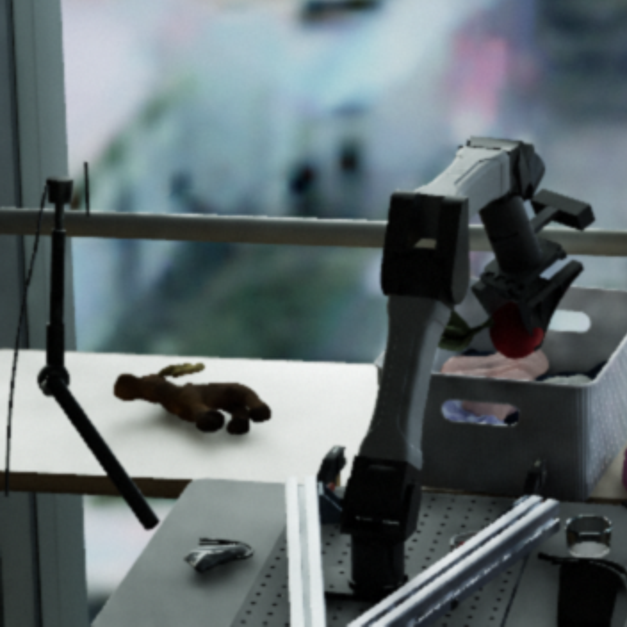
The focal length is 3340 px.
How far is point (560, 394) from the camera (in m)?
4.149
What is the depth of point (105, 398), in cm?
454.4
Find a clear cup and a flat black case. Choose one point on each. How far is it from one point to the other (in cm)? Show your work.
Clear cup: at (597, 535), depth ≈ 397.7 cm
Flat black case: at (590, 599), depth ≈ 384.7 cm
Difference across the image ≈ 6.2 cm
Depth difference = 397.7 - 384.7 = 13.0 cm
Distance = √(difference across the image² + depth difference²) = √(6.2² + 13.0²) = 14.4 cm
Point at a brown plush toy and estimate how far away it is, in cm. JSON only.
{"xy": [184, 401], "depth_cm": 442.7}
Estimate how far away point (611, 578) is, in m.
3.904
